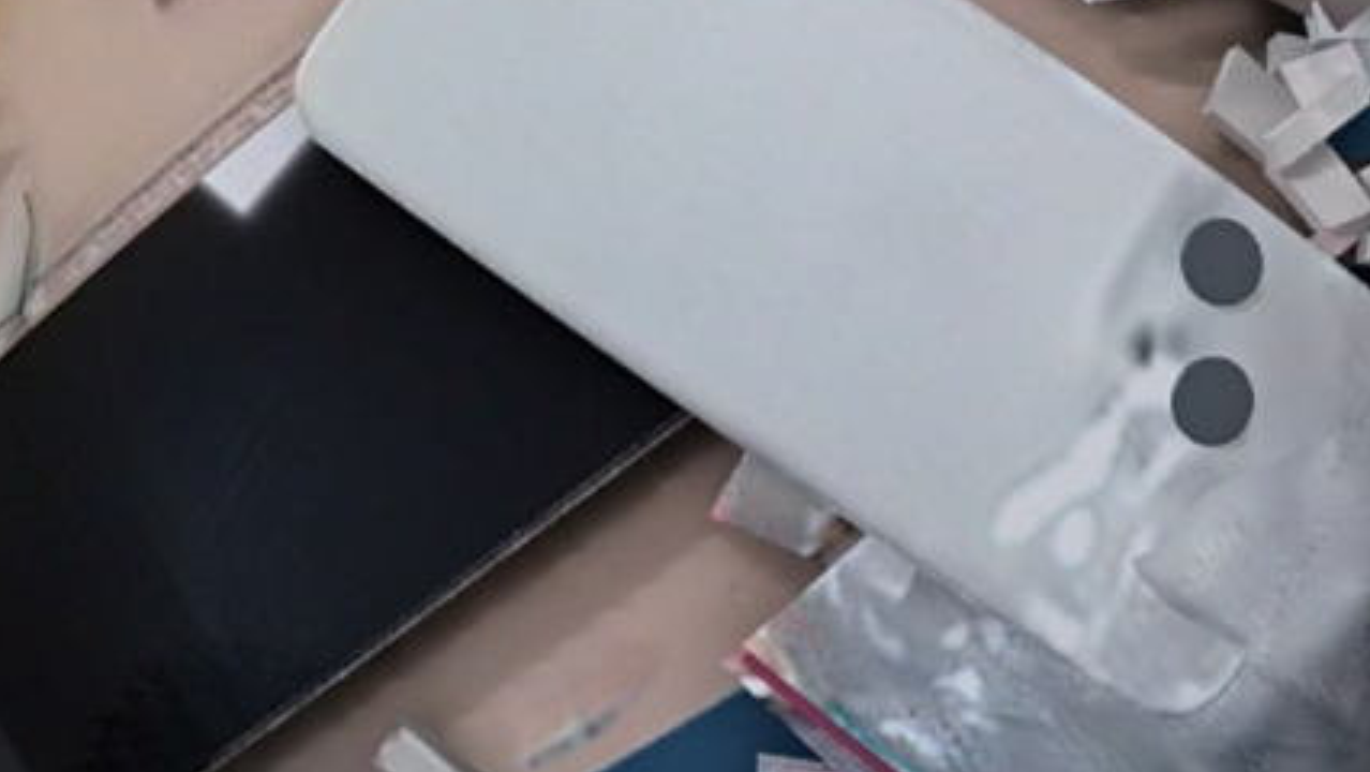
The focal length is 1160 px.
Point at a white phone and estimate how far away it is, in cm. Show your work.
Location: (657, 136)
Edges: (723, 433), (1003, 26)
Size in the image = sqrt((1003 - 723)**2 + (433 - 26)**2) = 494 px
True size ~ 6.1 cm
Depth = focal length * true size / size in the image = 1160 * 6.1 / 494 = 14.3 cm
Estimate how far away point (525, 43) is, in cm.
14.1
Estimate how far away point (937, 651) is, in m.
0.14
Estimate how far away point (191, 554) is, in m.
0.15
